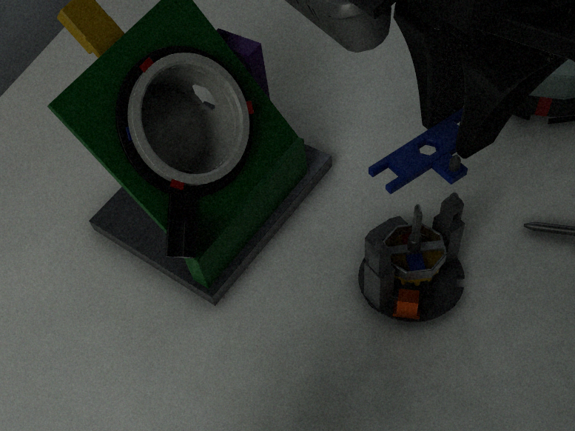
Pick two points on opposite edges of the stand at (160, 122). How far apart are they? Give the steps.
Real span ≈ 16.6 cm
Edge pixels: (91, 64), (283, 225)
Span in pixels = √((283 − 91)² + (225 − 64)²) = 251 px
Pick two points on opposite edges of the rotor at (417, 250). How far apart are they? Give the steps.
Real span ≈ 3.7 cm
Edge pixels: (394, 228), (438, 271)
Span in pixels = √((438 − 394)² + (271 − 228)²) = 62 px
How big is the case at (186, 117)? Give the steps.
Real span ≈ 7.9 cm
Edge pixels: (142, 73), (235, 166)
Span in pixels = √((235 − 142)² + (166 − 73)²) = 132 px
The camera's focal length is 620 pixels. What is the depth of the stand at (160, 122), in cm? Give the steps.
Distance = focal length × real span ÷ span in pixels = 620 × 16.6 ÷ 251 = 41.0 cm
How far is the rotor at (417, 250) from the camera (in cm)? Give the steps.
Distance = focal length × real span ÷ span in pixels = 620 × 3.7 ÷ 62 = 37.0 cm
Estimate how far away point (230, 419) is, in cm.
38.5
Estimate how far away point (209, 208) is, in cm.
39.8
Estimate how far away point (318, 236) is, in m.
0.440
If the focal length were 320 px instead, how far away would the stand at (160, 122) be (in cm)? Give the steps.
Distance = focal length × real span ÷ span in pixels = 320 × 16.6 ÷ 251 = 21.2 cm
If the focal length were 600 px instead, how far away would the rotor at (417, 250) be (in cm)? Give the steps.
Distance = focal length × real span ÷ span in pixels = 600 × 3.7 ÷ 62 = 35.8 cm
